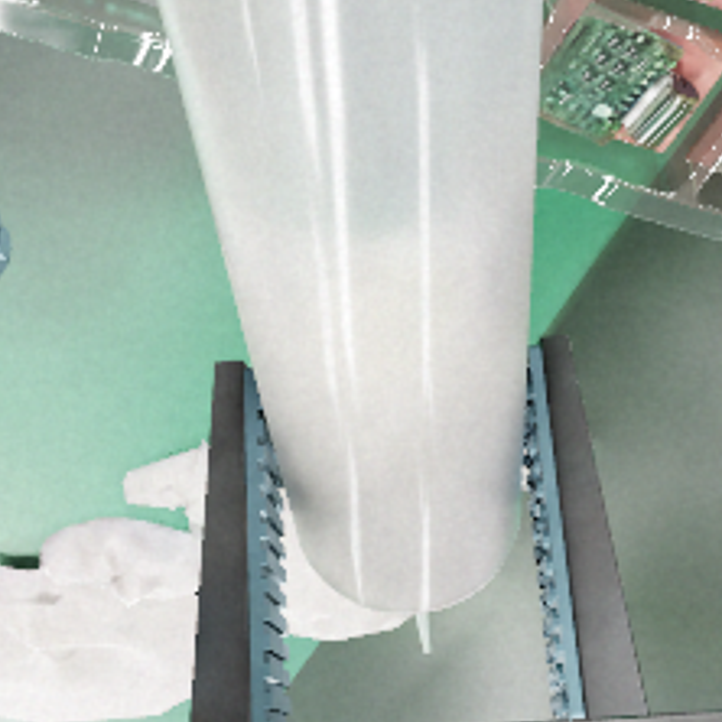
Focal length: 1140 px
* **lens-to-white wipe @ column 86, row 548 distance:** 69cm
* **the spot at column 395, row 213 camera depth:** 13cm
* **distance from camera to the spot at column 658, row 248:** 51cm
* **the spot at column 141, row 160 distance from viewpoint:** 47cm
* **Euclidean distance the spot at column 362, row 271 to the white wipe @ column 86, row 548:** 59cm
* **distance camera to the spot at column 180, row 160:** 47cm
